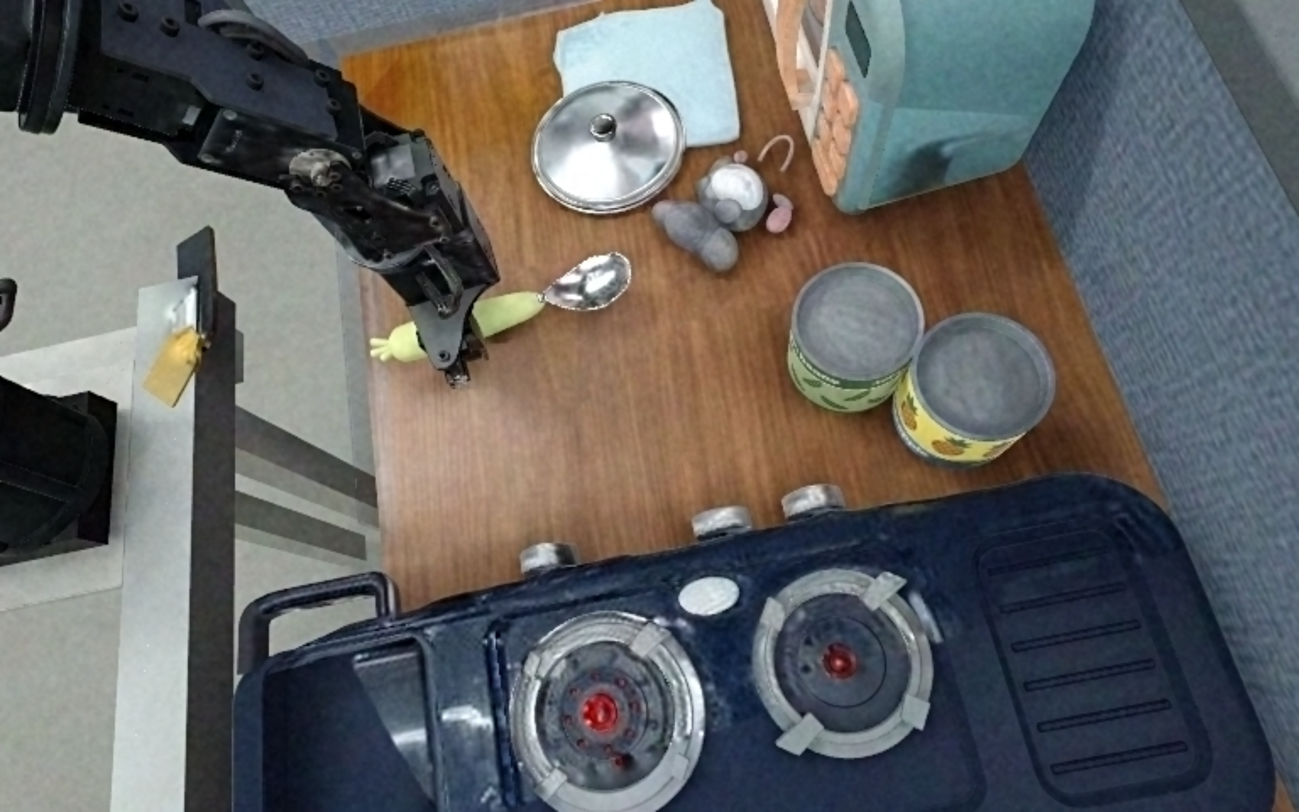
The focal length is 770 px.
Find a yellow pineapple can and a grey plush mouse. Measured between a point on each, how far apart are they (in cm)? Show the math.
Yellow pineapple can: pixel (964, 455), depth: about 37.5 cm
Grey plush mouse: pixel (721, 197), depth: about 44.1 cm
Offset across the image: about 18.3 cm
Depth offset = 44.1 - 37.5 = 6.6 cm
Straight-line distance = sqrt(offset across the image^2 + depth offset^2) = sqrt(18.3^2 + 6.6^2) = 19.5 cm
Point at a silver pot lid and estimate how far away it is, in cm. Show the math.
Position in the image: (608, 120)
Edge pixels: (531, 146), (686, 146)
Span in pixels = 686 - 531 = 155 px
Physical span: about 9.9 cm
Distance = focal length * physical span / span in pixels = 770 * 9.9 / 155 = 49.2 cm
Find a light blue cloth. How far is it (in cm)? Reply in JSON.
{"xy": [704, 73], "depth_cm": 49.4}
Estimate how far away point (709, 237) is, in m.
0.437
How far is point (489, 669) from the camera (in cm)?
34.9
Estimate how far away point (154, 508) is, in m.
0.443
